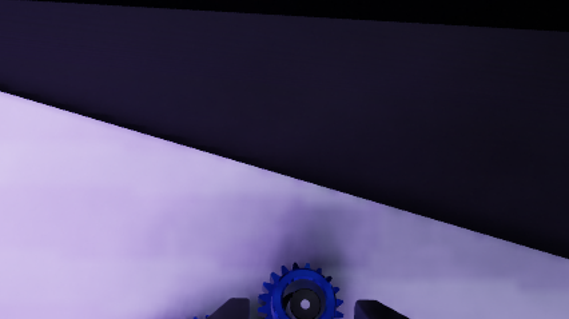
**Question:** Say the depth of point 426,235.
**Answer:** 6.0 inches, roughly.

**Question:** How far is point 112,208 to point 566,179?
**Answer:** That's roughly 5.7 inches.

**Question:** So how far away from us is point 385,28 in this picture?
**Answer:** I'd estimate 7.4 inches.

